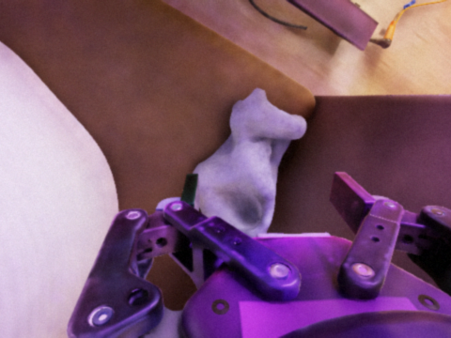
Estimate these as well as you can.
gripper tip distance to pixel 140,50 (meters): 0.206
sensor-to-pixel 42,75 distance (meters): 0.259
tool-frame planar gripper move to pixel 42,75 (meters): left 0.209; up 0.059
